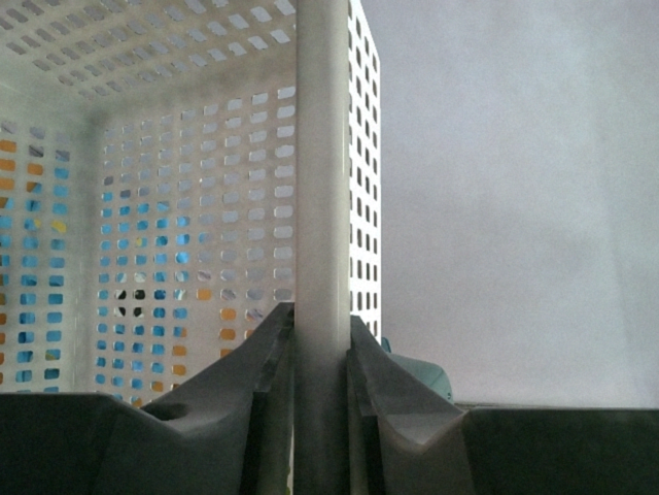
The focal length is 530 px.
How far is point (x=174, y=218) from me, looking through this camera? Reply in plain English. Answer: 27.8 centimeters.
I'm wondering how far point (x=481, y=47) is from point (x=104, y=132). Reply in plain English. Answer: 22.8 centimeters
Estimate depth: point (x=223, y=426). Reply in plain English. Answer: Somewhere near 6.3 centimeters.
